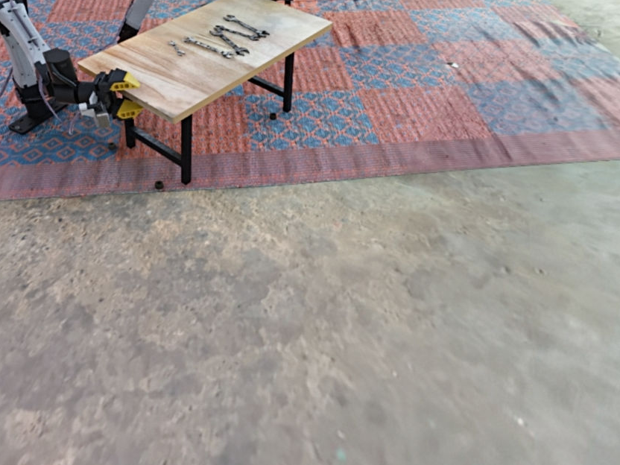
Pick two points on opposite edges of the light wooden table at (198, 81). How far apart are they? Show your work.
Physical size ≈ 65.6 cm
Edge pixels: (125, 127), (309, 14)
Size in pixels = √((309 − 125)² + (127 − 14)²) = 216 px
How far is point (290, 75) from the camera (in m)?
1.475
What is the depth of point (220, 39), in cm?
132.8
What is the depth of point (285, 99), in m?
1.541
